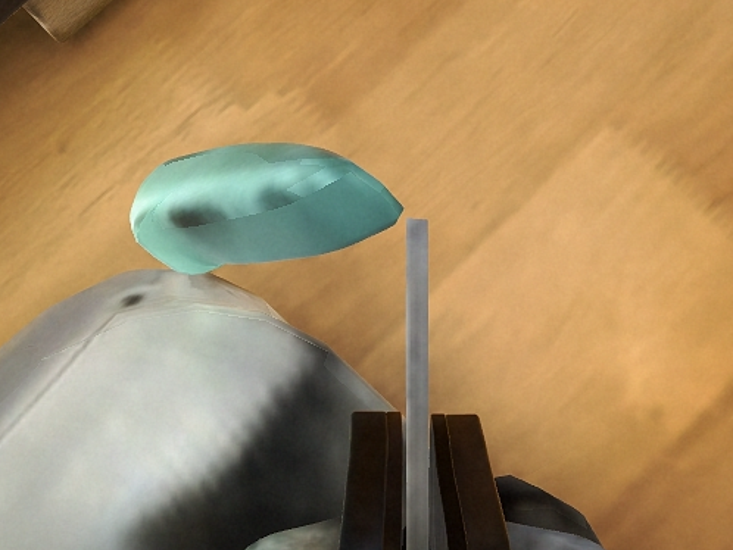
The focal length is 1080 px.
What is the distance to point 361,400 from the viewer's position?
16.8 cm

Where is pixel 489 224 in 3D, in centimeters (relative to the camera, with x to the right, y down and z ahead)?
(3.6, -1.5, 31.4)

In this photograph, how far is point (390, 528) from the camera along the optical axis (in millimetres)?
123

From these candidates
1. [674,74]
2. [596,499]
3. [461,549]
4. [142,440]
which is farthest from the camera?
[674,74]

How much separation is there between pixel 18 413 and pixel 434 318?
0.159 metres

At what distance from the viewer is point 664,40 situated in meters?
0.324

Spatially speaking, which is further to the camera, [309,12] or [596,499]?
[309,12]

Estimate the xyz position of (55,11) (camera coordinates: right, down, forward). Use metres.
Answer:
(-0.088, -0.075, 0.307)

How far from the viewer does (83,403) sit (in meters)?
0.161

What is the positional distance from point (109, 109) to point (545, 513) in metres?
0.207

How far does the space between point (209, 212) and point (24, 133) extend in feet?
0.644

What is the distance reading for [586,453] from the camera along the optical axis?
30.3 centimetres

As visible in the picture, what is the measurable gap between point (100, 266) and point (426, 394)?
0.210 meters

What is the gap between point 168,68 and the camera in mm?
322

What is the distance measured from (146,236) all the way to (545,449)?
0.559 feet

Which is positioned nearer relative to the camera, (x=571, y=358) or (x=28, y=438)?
(x=28, y=438)

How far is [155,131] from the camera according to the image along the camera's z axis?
0.319 meters

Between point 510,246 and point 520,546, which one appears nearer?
point 520,546

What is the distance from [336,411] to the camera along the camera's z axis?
16.4 centimetres

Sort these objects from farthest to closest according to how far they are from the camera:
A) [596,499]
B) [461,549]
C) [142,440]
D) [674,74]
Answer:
[674,74]
[596,499]
[142,440]
[461,549]

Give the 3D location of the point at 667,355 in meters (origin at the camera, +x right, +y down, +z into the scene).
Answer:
(0.086, 0.023, 0.308)

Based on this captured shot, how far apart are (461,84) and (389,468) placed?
204 mm

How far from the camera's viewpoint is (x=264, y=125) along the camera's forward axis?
319mm
